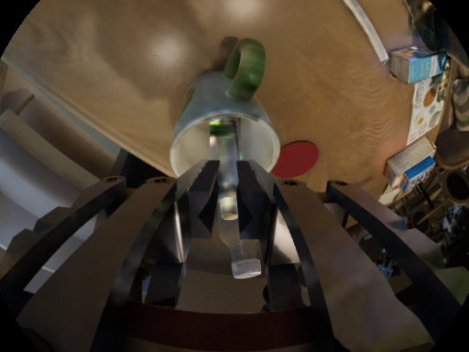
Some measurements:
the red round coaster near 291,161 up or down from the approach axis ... down
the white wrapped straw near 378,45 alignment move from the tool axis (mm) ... right: 189, then up: 156
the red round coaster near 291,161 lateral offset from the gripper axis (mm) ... right: 104
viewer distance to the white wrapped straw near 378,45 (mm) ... 133
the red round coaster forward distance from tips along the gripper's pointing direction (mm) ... 172
